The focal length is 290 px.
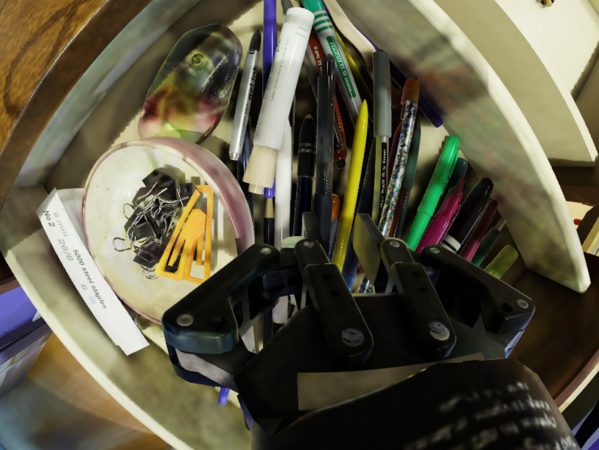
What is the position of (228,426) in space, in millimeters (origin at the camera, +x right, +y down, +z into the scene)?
(-55, 168, 198)

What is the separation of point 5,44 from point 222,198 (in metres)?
0.130

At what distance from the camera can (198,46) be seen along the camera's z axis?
0.532 feet

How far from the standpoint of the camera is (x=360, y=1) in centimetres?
13.9

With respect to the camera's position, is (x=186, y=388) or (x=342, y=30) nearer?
(x=342, y=30)

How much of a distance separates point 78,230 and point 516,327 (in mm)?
244

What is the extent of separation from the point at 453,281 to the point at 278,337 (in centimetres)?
8.7

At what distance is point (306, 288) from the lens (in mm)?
99

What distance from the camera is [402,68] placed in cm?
17.1

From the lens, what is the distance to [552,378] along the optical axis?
11.6cm

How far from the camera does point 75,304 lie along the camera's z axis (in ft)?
0.518

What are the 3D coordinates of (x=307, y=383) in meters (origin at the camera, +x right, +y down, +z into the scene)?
(0.002, 0.038, 0.063)

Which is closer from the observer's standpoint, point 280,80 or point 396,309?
point 396,309

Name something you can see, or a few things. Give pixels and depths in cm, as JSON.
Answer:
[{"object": "dark red pen", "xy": [474, 245], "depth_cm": 18.4}, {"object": "black pen", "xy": [325, 96], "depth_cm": 15.5}]

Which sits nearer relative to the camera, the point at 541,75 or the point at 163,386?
the point at 541,75

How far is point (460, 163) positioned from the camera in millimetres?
180

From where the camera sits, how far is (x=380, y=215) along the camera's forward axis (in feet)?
0.568

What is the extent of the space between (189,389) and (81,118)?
0.772 ft
